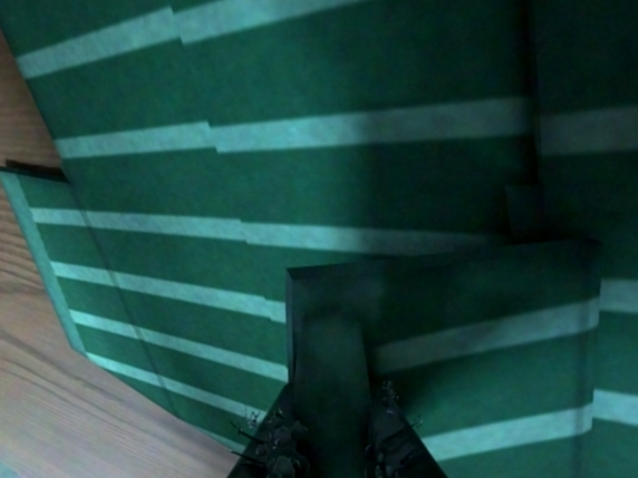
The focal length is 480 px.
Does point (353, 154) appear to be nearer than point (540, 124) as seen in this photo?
No

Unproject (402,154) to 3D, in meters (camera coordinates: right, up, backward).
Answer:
(0.016, 0.017, -0.096)

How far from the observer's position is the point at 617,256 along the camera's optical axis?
81 mm

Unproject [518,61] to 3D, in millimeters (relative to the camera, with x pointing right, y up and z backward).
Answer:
(32, 28, -78)

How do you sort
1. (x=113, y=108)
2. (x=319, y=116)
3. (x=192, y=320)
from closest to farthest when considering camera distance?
1. (x=319, y=116)
2. (x=113, y=108)
3. (x=192, y=320)

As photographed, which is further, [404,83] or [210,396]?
[210,396]

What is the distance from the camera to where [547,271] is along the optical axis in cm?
8.2

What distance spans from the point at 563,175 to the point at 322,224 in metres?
0.05

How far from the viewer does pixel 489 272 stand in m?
0.08

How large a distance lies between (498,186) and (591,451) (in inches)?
2.39

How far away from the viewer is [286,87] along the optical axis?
102 mm

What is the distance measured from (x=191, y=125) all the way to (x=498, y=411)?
9.6cm

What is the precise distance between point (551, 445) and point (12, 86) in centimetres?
19.1

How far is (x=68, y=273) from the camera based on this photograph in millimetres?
200

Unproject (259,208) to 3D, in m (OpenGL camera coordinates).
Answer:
(-0.015, 0.008, -0.124)

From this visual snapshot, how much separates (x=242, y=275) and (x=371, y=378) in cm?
6.4

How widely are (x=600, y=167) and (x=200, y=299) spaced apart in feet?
0.40

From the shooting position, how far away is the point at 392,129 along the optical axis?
0.311 ft

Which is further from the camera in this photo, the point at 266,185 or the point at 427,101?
the point at 266,185

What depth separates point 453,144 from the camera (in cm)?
9.0

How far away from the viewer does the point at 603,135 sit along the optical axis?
7.3 centimetres

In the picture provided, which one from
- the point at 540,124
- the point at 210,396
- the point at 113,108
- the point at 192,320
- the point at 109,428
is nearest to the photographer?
the point at 540,124

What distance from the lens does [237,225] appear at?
0.13 meters
